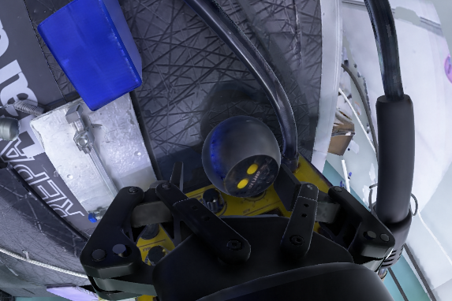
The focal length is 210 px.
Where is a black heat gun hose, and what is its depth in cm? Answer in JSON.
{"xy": [257, 63], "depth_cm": 11.9}
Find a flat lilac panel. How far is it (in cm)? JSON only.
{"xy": [71, 290], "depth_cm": 25.4}
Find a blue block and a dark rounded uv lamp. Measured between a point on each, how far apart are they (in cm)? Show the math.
Blue block: at (83, 50), depth ≈ 7.4 cm
Dark rounded uv lamp: at (244, 145), depth ≈ 13.7 cm
Offset in the image plane ≈ 8.8 cm
Depth offset = 13.7 − 7.4 = 6.3 cm
Straight-line distance = √(offset in the image plane² + depth offset²) = √(8.8² + 6.3²) = 10.8 cm
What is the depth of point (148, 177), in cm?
18.4
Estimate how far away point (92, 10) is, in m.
0.065
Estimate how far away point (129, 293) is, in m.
0.070
